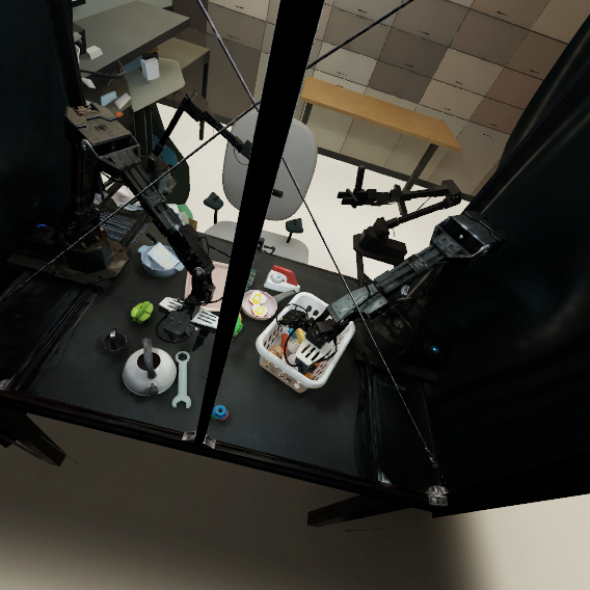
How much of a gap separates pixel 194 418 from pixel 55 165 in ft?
2.74

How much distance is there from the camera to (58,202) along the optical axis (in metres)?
0.92

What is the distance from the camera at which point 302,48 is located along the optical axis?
0.543ft

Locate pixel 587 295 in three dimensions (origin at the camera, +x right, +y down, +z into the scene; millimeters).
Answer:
(543, 12, 661)

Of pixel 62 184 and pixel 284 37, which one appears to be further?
pixel 62 184

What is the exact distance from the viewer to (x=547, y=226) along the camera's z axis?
80.0 centimetres

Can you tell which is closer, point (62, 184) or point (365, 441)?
point (365, 441)

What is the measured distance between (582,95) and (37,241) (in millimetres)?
1392

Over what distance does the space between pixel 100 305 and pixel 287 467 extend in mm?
663

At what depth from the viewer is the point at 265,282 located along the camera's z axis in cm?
105.3

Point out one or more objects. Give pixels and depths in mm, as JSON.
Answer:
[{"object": "white basket", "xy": [302, 380], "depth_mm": 716}, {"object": "white kettle", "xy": [142, 376], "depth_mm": 635}]

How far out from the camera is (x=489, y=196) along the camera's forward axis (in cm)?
101.8

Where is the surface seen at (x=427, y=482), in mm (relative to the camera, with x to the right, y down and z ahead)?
(322, 478, 762)

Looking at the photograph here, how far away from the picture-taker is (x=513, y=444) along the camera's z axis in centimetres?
64.3

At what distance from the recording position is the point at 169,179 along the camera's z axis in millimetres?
1248

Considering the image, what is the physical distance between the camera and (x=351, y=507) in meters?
0.96

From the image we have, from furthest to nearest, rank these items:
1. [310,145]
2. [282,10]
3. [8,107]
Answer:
[310,145] > [8,107] > [282,10]

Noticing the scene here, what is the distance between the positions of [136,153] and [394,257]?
3.502ft
